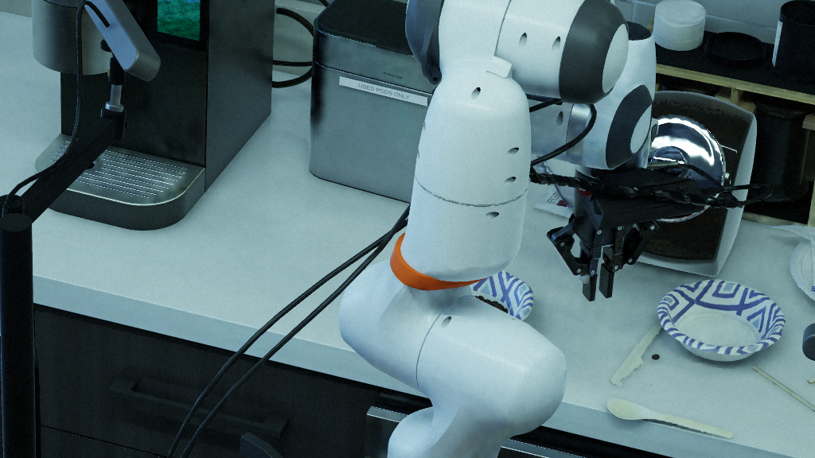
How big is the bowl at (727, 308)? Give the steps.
Physical size ≈ 14.9 cm
Opposite edges: (661, 300), (778, 339)
Size in pixels = √((778 − 661)² + (339 − 300)²) = 123 px
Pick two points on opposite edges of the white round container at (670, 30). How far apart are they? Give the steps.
Physical size ≈ 6.3 cm
Opposite edges: (654, 22), (704, 27)
Size in pixels = √((704 − 654)² + (27 − 22)²) = 50 px
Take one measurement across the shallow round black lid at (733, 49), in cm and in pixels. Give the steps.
Physical size ≈ 7.5 cm
Opposite edges: (705, 46), (764, 54)
Size in pixels = √((764 − 705)² + (54 − 46)²) = 60 px
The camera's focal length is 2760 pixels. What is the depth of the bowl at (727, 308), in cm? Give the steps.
Depth = focal length × physical size ÷ size in pixels = 2760 × 14.9 ÷ 123 = 334.3 cm
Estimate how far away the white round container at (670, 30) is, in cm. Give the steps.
Depth = focal length × physical size ÷ size in pixels = 2760 × 6.3 ÷ 50 = 347.8 cm
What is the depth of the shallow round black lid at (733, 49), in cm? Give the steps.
Depth = focal length × physical size ÷ size in pixels = 2760 × 7.5 ÷ 60 = 345.0 cm
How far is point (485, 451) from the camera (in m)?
2.741
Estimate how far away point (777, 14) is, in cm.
352.0
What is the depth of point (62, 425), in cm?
343.9
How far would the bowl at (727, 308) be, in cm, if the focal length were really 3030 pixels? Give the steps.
Depth = focal length × physical size ÷ size in pixels = 3030 × 14.9 ÷ 123 = 367.0 cm
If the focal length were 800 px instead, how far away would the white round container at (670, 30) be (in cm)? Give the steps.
Depth = focal length × physical size ÷ size in pixels = 800 × 6.3 ÷ 50 = 100.8 cm
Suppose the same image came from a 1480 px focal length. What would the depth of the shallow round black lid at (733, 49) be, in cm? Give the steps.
Depth = focal length × physical size ÷ size in pixels = 1480 × 7.5 ÷ 60 = 185.0 cm
